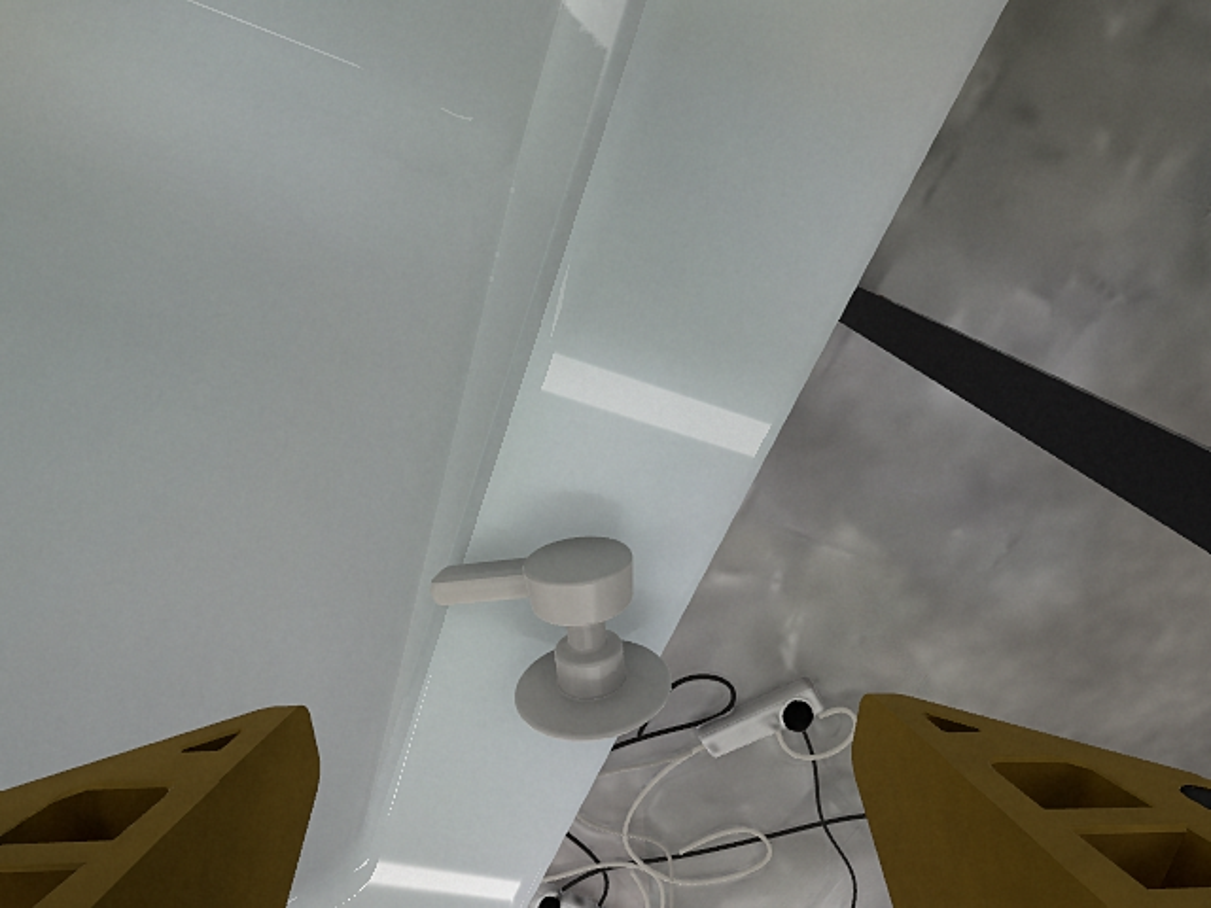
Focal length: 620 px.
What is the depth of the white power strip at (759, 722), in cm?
99.6
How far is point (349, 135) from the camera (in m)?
0.500
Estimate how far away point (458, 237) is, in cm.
47.2
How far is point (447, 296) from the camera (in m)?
0.433
